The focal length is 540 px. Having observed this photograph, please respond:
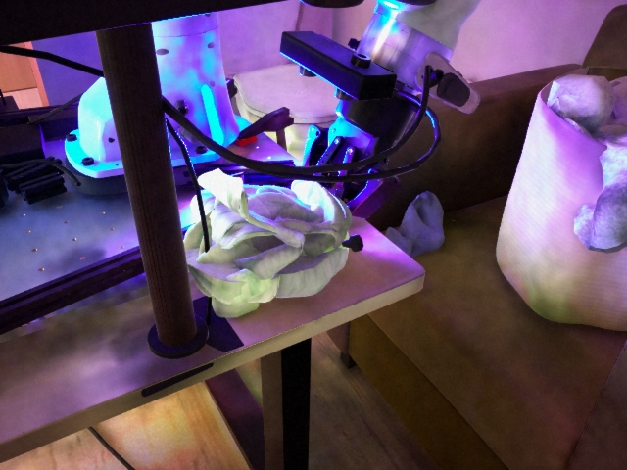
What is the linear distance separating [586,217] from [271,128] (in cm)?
46.7

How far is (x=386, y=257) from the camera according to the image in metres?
0.591

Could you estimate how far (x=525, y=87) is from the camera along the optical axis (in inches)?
45.86

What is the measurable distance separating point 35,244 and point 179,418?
830mm

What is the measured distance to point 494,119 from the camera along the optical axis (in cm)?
115.0

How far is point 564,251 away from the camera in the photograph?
2.628 feet

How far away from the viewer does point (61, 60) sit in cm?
32.3

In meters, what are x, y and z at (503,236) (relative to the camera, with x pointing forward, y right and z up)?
(0.952, 0.336, -0.003)

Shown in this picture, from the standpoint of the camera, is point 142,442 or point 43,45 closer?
point 142,442

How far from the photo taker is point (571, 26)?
138.1 cm

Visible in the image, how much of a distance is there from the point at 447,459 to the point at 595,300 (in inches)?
17.16

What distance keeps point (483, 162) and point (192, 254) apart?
887 millimetres

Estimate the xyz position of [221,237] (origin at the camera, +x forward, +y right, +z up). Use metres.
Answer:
(0.468, -0.080, -0.002)

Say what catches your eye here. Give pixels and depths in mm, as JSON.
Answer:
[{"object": "grey blue rag", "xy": [418, 229], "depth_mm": 1056}]

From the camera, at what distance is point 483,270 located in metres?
1.021

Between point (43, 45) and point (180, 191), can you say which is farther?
point (43, 45)

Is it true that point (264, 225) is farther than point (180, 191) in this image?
No

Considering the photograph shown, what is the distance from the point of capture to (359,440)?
4.074 feet
